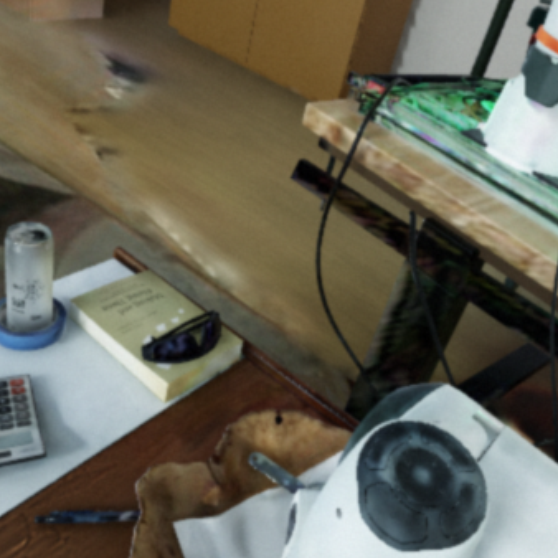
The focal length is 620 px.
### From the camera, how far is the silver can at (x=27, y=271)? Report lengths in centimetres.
Its depth is about 78.2 centimetres.

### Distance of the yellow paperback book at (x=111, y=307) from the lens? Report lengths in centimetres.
The depth is 88.6 centimetres.

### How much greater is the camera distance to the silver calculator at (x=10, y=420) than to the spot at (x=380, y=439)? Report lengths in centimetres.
About 39.8 centimetres.

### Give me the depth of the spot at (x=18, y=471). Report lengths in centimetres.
69.0 centimetres.

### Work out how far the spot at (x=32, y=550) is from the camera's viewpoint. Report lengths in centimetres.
It's about 62.6 centimetres away.

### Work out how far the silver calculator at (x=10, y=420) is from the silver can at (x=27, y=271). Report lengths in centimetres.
Around 18.0 centimetres.

